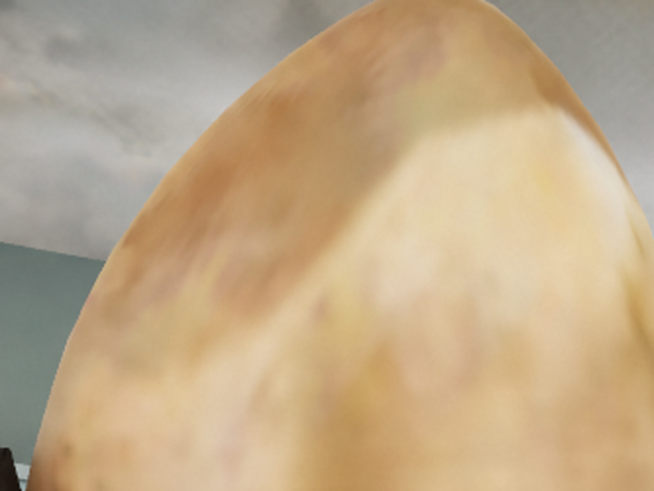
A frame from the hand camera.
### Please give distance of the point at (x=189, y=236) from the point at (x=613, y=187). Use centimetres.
The distance is about 4 cm.

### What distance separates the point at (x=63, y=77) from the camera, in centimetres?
I'd estimate 21 cm.

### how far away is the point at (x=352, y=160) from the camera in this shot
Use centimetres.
About 9 cm from the camera.

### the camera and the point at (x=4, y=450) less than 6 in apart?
yes

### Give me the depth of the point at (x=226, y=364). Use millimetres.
The camera is 82 mm from the point at (x=226, y=364).

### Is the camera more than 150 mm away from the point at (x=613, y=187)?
no

